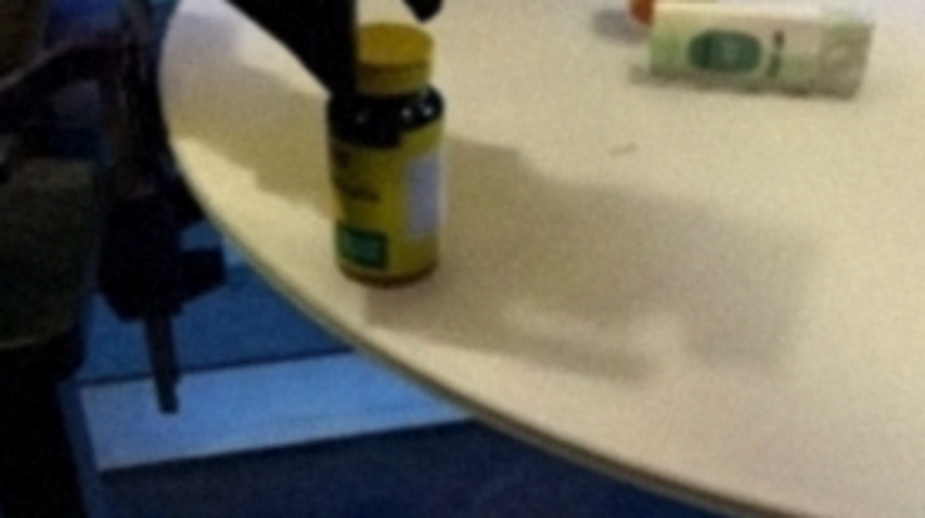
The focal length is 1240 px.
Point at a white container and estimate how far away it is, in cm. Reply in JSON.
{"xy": [788, 42], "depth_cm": 68.1}
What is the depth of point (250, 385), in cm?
213.8
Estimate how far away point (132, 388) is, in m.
2.137
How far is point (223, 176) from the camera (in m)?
0.618
